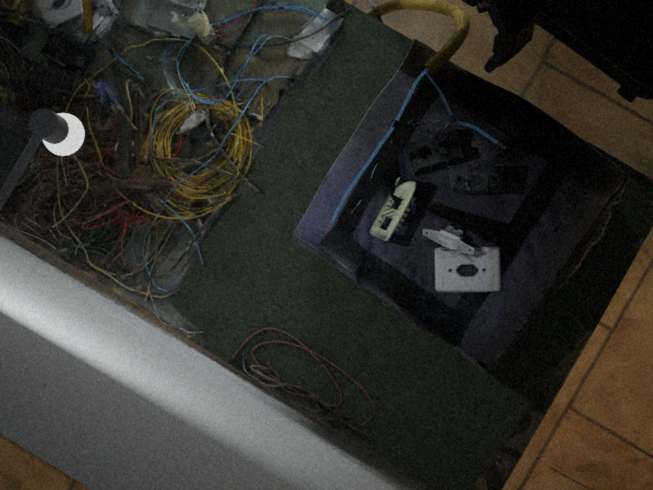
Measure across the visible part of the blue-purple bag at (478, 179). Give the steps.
Actual size: about 44.9 cm
Edges: (392, 306), (531, 103)
Size in the image = sqrt((531 - 392)^2 + (306 - 103)^2) = 246 px
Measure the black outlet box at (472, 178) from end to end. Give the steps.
Actual size: about 9.3 cm
Edges: (449, 179), (502, 178)
Size in the image = sqrt((502 - 449)^2 + (179 - 178)^2) = 53 px
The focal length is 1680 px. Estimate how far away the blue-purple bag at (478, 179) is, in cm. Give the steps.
Distance = focal length * actual size / size in the image = 1680 * 44.9 / 246 = 306.6 cm
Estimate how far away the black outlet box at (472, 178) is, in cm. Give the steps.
Distance = focal length * actual size / size in the image = 1680 * 9.3 / 53 = 294.8 cm
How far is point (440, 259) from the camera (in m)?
3.04
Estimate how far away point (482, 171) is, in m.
2.99
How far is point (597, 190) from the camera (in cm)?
304.7
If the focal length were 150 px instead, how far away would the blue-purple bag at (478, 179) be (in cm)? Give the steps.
Distance = focal length * actual size / size in the image = 150 * 44.9 / 246 = 27.4 cm
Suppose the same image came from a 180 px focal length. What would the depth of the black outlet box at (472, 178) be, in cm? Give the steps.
Distance = focal length * actual size / size in the image = 180 * 9.3 / 53 = 31.6 cm
